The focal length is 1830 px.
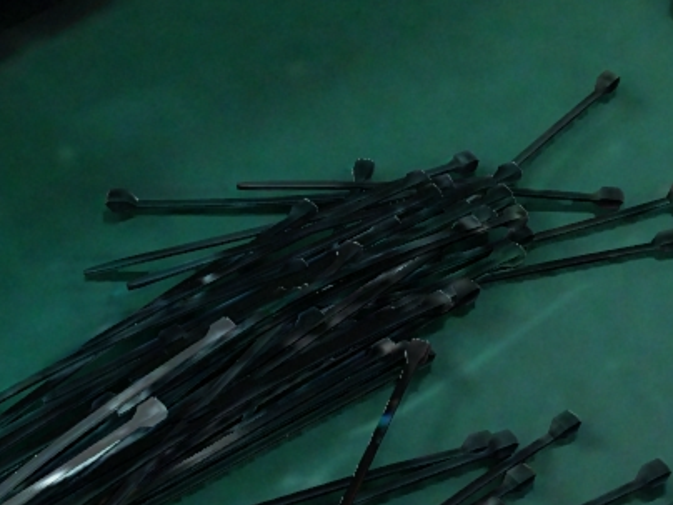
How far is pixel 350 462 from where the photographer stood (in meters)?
0.321

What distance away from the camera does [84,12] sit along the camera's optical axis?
0.413m

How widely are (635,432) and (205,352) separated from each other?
78mm

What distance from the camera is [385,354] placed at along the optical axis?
334mm

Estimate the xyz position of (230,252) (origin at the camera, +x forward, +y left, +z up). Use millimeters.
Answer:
(349, 20, 0)

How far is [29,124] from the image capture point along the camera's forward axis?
38.7 centimetres

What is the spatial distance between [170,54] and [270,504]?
0.125 m

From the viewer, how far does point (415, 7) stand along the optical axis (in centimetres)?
40.9

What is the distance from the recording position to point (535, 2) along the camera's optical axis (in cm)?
40.8

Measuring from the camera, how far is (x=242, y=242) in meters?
0.360

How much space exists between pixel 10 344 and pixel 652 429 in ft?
0.390

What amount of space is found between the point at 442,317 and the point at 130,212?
68mm

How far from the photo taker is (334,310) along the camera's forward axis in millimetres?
341

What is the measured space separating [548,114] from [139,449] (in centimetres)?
11.8

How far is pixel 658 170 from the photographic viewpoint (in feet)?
1.209

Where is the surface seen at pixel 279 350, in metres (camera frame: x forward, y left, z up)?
(0.335, 0.010, -0.018)

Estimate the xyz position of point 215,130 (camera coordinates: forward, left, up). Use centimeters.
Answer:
(38.3, 2.5, 2.5)
